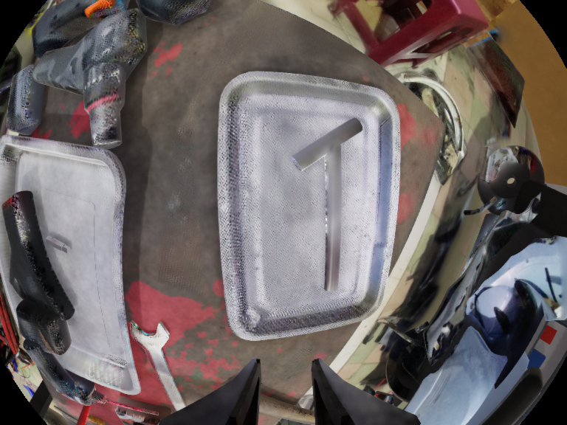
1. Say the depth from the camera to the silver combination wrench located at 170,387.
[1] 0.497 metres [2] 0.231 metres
[2]
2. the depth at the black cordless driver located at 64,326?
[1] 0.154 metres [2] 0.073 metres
[1]
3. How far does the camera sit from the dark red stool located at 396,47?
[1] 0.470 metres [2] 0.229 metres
[1]
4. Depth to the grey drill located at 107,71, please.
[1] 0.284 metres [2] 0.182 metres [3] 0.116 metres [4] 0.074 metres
[3]
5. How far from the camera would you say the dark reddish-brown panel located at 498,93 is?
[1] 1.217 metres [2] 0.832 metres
[2]
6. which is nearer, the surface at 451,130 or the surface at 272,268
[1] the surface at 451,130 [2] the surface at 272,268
[2]
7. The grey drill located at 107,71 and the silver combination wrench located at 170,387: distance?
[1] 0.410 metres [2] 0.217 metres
[1]
